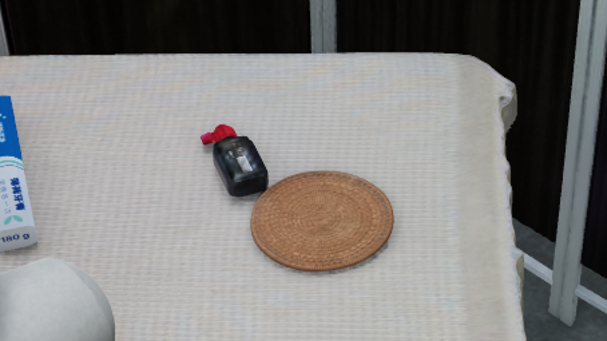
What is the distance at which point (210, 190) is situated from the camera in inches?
74.86

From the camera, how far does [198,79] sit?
6.718 feet

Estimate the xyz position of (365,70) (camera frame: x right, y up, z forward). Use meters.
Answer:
(0.077, 0.125, 2.053)

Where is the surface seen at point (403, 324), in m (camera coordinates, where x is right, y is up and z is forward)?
(0.105, -0.163, 1.742)

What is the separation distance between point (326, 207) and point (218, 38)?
0.917 meters

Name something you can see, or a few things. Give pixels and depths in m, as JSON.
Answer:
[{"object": "brown round woven coaster", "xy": [328, 210], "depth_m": 1.859}, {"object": "small black bottle", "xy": [237, 161], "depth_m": 1.887}]

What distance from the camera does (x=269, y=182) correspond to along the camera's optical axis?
1.908 meters

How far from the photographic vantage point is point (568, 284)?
2.642 metres

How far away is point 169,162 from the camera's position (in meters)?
1.938

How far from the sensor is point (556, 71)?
7.922 feet

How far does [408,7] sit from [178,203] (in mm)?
831

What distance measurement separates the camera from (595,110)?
7.806 ft

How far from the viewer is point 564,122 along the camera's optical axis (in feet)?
8.067

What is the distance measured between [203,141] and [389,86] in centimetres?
24.9
